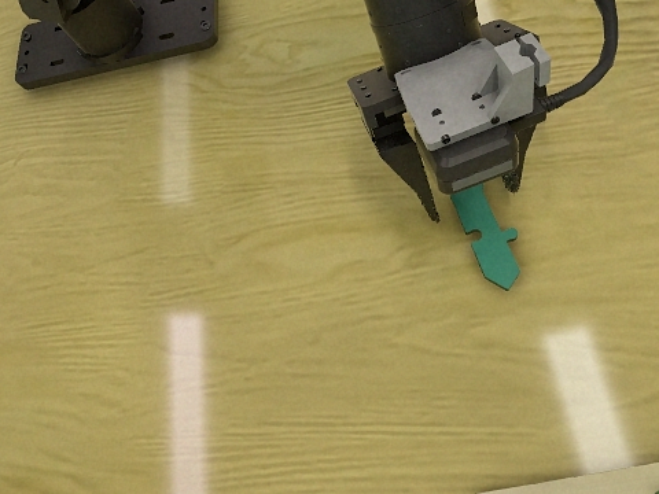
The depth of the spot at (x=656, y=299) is 38.5 cm.
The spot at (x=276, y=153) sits 48.4 cm from the camera.
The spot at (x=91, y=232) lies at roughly 49.8 cm from the camera.
